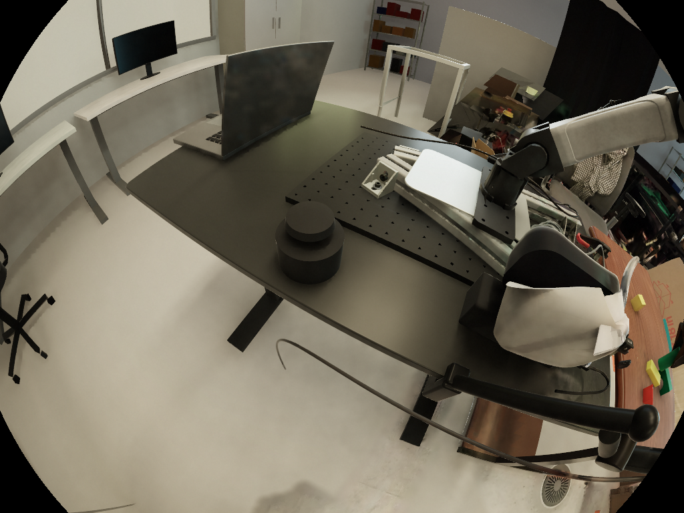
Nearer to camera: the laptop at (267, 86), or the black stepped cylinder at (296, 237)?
The black stepped cylinder
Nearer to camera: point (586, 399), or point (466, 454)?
Point (586, 399)
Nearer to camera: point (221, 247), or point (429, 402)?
Point (221, 247)
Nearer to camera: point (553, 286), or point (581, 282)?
Point (581, 282)
